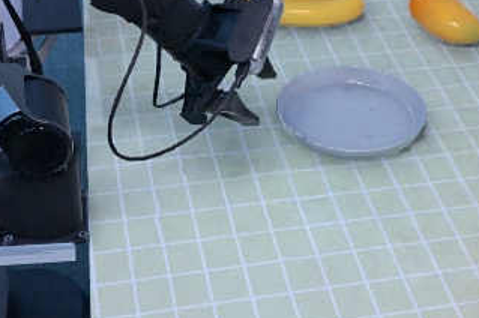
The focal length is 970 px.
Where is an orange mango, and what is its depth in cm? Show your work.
Position in the image: (440, 23)
Edges: (432, 34), (460, 1)
Size in the image = sqrt((460 - 432)^2 + (34 - 1)^2) = 43 px
Real size ≈ 5.9 cm
Depth = focal length * real size / size in the image = 970 * 5.9 / 43 = 133.1 cm
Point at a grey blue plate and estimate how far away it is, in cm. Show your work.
Position in the image: (343, 122)
Edges: (278, 113), (426, 113)
Size in the image = 426 - 278 = 148 px
Real size ≈ 18.3 cm
Depth = focal length * real size / size in the image = 970 * 18.3 / 148 = 119.9 cm
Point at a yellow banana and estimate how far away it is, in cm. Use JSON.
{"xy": [332, 8], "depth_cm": 134.7}
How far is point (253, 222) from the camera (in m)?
1.04
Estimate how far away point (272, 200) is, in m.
1.07
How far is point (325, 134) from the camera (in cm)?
117.2
